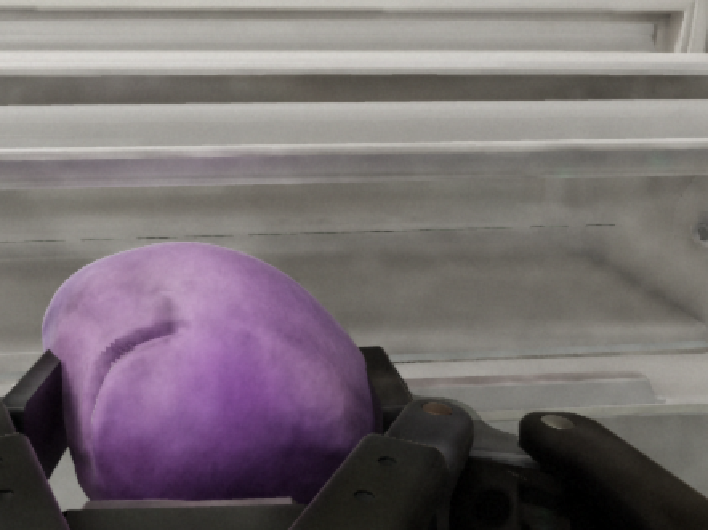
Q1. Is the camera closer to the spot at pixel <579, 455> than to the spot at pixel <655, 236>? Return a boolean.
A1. True

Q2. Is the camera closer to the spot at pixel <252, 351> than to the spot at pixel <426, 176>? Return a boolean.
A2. True

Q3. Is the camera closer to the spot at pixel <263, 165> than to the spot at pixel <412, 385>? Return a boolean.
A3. True

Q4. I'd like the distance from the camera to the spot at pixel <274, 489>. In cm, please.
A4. 11.7

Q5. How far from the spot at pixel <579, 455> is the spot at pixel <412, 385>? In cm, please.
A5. 11.5

